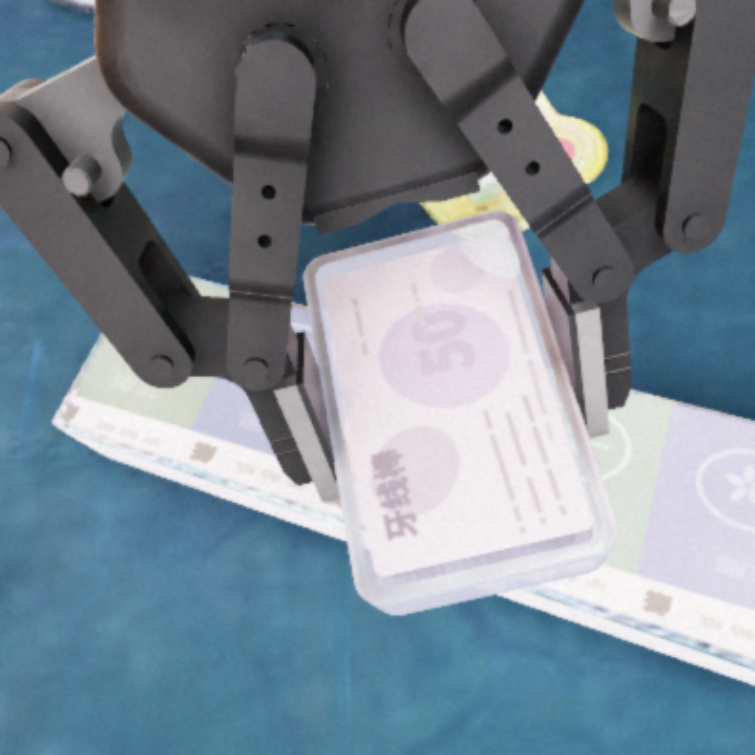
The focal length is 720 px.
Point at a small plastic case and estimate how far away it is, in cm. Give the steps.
Position in the image: (409, 322)
Endpoints: (411, 231), (495, 593)
Size in pixels = √((495 − 411)² + (593 − 231)²) = 372 px
Actual size ≈ 9.2 cm
Distance = focal length × actual size ÷ size in pixels = 720 × 9.2 ÷ 372 = 17.8 cm
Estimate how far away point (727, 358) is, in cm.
29.0
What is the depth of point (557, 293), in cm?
15.7
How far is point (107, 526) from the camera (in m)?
0.303
